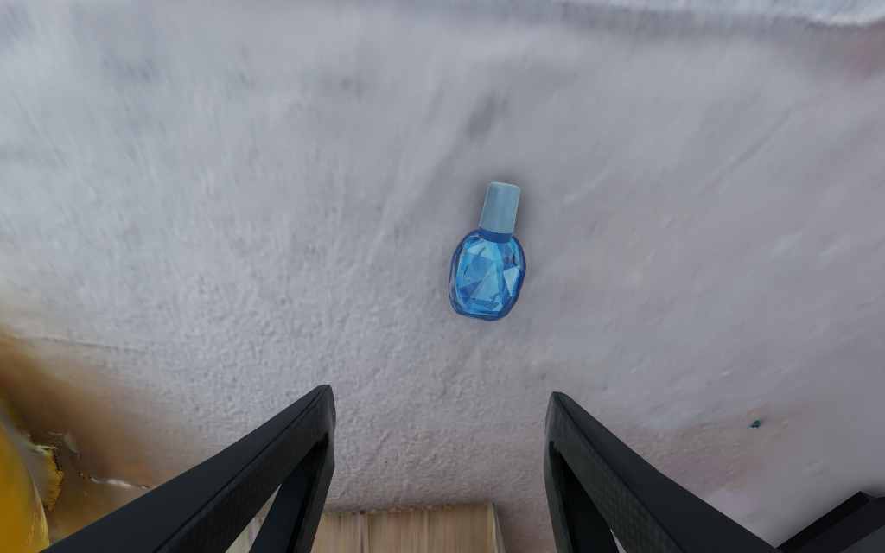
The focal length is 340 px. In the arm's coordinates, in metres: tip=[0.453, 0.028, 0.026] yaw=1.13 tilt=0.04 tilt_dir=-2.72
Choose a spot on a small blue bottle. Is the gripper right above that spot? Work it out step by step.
Small blue bottle: pixel (493, 281)
Spot straight below the gripper: (447, 295)
Error right in the image ≈ 0.019 m
Error up in the image ≈ 0.016 m
Image right, in the arm's axes = (cos(yaw), sin(yaw)) = (cos(1.13), sin(1.13)) = (0.427, 0.904)
Image up, in the arm's axes = (-sin(yaw), cos(yaw)) = (-0.904, 0.427)
Move = error right · image right + error up · image up = 0.019 · (0.427, 0.904) + 0.016 · (-0.904, 0.427) = (-0.006, 0.024) m
Target = tip + move = (0.453, 0.028) + (-0.006, 0.024) = (0.447, 0.052) m
Length of the move = √((-0.006)² + 0.024²) = 0.025 m
Lined up (within 0.02 m)? 0.025 ≥ 0.02, so no
